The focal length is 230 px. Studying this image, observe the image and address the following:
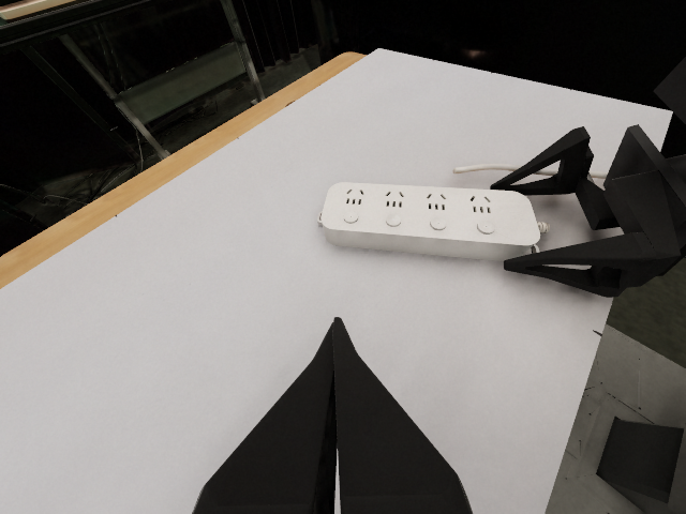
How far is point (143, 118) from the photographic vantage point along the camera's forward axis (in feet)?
4.179

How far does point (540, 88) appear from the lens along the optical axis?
1.230 feet

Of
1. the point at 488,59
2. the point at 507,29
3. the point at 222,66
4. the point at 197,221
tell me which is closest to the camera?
the point at 197,221

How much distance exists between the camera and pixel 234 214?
290mm

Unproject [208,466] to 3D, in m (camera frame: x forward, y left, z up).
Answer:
(0.166, 0.098, -0.152)

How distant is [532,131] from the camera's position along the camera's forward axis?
12.70 inches

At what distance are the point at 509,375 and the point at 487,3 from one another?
1.604 metres

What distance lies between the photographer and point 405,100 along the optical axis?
1.284ft

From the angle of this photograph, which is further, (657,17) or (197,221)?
(657,17)

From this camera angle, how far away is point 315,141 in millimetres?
353

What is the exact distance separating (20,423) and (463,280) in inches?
15.89

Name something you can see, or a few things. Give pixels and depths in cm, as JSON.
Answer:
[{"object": "white power strip", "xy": [446, 227], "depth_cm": 21.6}]

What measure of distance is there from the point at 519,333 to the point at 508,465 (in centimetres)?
9.3

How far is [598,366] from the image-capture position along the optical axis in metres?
0.505

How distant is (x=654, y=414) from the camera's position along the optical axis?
1.498ft

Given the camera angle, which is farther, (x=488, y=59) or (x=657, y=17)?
(x=488, y=59)

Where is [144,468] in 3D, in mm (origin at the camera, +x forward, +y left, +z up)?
(169, 147, -156)

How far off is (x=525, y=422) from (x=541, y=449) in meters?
0.016
